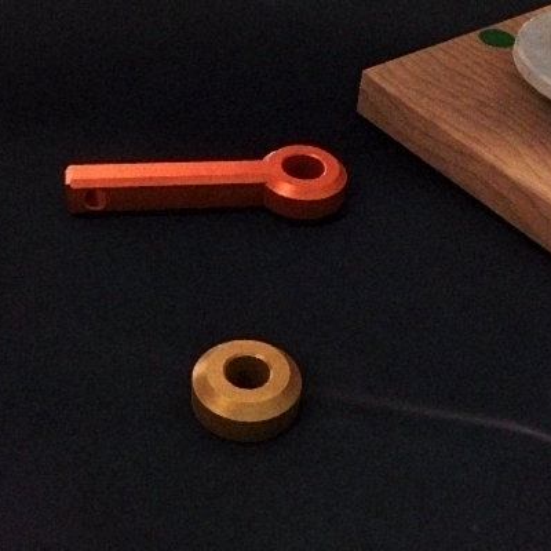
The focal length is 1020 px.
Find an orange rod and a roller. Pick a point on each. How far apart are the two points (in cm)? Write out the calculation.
Orange rod: at (259, 183), depth: about 29.4 cm
Roller: at (277, 401), depth: about 23.0 cm
Offset across the image: about 5.5 cm
Depth offset = 29.4 - 23.0 = 6.4 cm
Straight-line distance = sqrt(offset across the image^2 + depth offset^2) = sqrt(5.5^2 + 6.4^2) = 8.4 cm
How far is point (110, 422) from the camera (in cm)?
23.5
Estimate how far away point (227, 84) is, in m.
0.351
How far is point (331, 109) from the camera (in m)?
0.345
